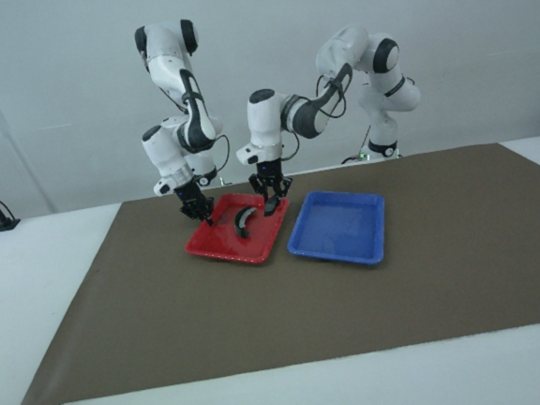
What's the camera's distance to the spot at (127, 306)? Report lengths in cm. 81.9 centimetres.
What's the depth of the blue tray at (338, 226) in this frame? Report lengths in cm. 99.6 centimetres.
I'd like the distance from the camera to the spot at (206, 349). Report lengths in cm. 69.2 centimetres.
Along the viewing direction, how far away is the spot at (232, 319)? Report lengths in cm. 75.1 centimetres.
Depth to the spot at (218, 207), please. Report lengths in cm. 111.9 centimetres.
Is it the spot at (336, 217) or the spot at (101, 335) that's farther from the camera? The spot at (336, 217).
